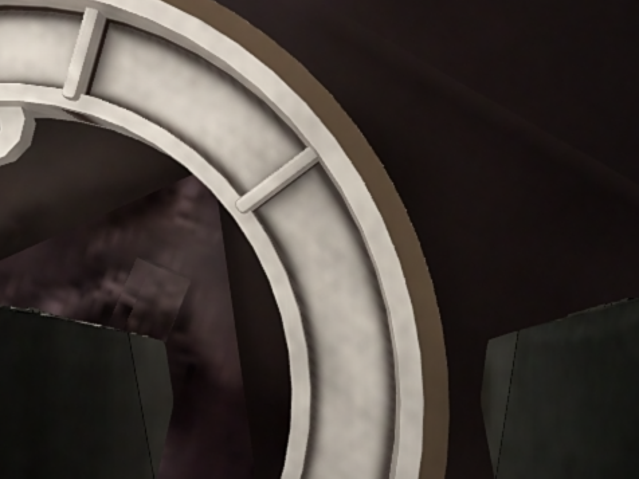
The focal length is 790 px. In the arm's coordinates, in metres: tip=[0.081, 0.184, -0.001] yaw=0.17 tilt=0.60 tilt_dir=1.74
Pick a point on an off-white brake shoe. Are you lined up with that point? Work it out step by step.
Off-white brake shoe: at (291, 193)
Where the gripper would land if lowered straight down: (325, 324)
Gap right in the image ≈ -0.005 m
Gap up in the image ≈ 0.020 m
Image right, in the arm's axes = (cos(yaw), sin(yaw)) = (cos(0.17), sin(0.17)) = (0.986, 0.169)
Image up, in the arm's axes = (-sin(yaw), cos(yaw)) = (-0.169, 0.986)
Move = gap right × image right + gap up × image up = -0.005 × (0.986, 0.169) + 0.020 × (-0.169, 0.986) = (-0.008, 0.019) m
Target = tip + move = (0.081, 0.184) + (-0.008, 0.019) = (0.073, 0.203) m
Distance to move = √((-0.008)² + 0.019²) = 0.021 m
Lined up (within 0.02 m)? 0.021 ≥ 0.02, so no
